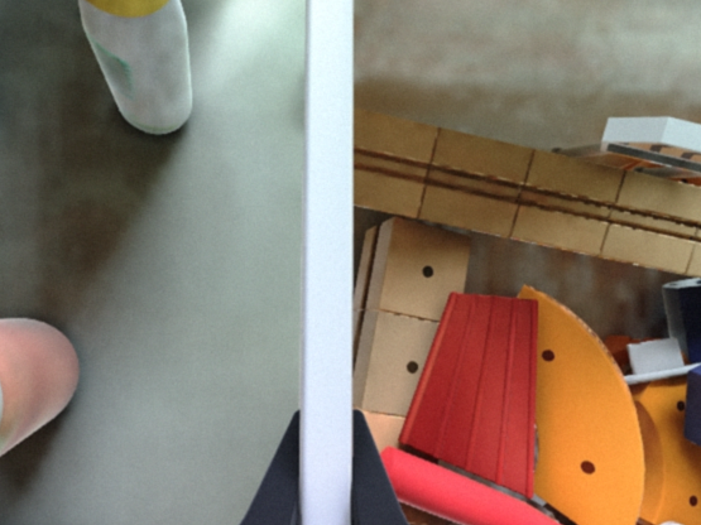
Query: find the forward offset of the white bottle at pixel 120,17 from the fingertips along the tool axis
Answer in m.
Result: 0.137
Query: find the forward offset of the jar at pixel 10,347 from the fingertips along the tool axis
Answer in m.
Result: 0.068
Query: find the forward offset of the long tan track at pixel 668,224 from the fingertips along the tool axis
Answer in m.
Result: 0.079
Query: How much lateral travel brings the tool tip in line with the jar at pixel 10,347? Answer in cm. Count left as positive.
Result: 13.7
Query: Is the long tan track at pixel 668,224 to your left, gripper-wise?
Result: no
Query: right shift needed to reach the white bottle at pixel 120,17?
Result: no
